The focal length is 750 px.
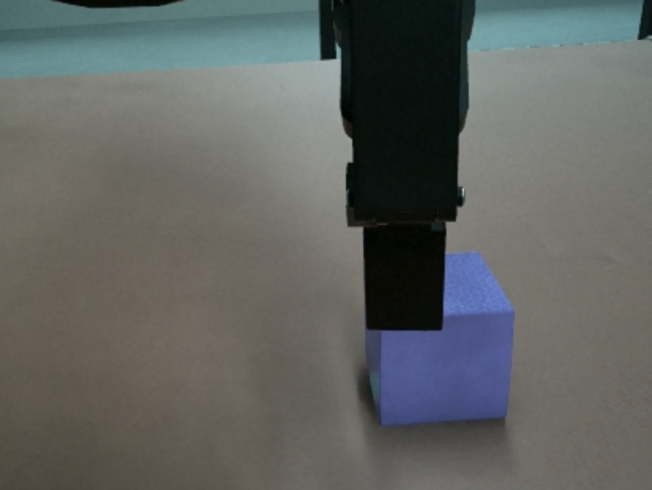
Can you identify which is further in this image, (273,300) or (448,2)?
(273,300)

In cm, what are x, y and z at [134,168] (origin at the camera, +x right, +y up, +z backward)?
(-18.1, 7.2, -69.8)

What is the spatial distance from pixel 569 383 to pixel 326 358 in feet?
0.415

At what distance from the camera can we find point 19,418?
37.1 centimetres

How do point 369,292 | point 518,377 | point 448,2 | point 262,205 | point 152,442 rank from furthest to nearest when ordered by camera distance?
point 262,205, point 518,377, point 152,442, point 369,292, point 448,2

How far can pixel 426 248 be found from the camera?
0.669ft

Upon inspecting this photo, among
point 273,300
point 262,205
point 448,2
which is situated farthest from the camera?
point 262,205

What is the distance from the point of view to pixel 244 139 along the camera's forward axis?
763 millimetres

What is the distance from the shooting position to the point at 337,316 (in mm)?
451

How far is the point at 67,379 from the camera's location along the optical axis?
40.0 centimetres

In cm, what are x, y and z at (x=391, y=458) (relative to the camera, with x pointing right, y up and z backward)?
(2.9, -9.7, -34.1)

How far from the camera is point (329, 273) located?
19.67 inches

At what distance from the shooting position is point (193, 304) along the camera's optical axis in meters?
0.469

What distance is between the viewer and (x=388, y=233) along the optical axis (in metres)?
0.201

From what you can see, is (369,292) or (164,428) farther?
(164,428)

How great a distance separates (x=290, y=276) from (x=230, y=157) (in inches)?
9.96

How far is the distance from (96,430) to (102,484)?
0.039m

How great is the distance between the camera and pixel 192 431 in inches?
14.15

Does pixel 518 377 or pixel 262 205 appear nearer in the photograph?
pixel 518 377

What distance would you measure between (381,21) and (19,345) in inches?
13.68

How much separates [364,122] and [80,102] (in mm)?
828

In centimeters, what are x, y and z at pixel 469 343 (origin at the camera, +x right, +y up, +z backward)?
(6.5, -4.5, -34.2)

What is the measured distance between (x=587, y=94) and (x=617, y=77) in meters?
0.092
